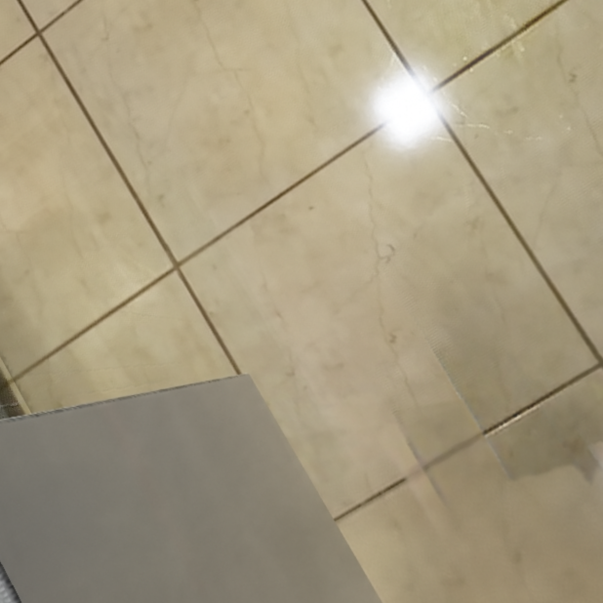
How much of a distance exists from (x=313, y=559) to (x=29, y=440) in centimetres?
21.1

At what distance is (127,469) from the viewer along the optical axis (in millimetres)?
303

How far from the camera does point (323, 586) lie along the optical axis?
1.356 ft

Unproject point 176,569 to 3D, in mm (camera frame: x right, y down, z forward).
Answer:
(-46, 98, 292)

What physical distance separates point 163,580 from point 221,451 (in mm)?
117

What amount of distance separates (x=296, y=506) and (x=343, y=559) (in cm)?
5.1

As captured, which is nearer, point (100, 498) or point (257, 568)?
point (100, 498)

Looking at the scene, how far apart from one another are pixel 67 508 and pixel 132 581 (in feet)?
0.109

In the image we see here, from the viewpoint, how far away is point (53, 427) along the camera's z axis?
27.4 centimetres

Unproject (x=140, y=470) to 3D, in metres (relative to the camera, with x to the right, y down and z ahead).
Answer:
(-0.063, 0.066, 0.311)

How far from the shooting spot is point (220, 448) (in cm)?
39.6

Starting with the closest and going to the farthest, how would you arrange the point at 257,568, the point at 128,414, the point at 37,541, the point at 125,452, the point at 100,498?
the point at 37,541
the point at 100,498
the point at 125,452
the point at 128,414
the point at 257,568

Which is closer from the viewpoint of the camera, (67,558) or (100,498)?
(67,558)

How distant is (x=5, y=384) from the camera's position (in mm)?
1280

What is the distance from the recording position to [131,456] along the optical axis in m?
0.311

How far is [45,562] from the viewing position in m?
0.230

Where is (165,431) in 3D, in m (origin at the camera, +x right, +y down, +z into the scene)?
(-0.060, 0.057, 0.351)

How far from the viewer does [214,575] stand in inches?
12.43

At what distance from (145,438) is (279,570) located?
9.9 centimetres

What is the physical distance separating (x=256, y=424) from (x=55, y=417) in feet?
0.647

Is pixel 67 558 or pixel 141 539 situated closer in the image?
pixel 67 558

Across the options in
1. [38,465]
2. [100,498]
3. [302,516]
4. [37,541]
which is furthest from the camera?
[302,516]

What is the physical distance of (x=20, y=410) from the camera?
4.182 feet
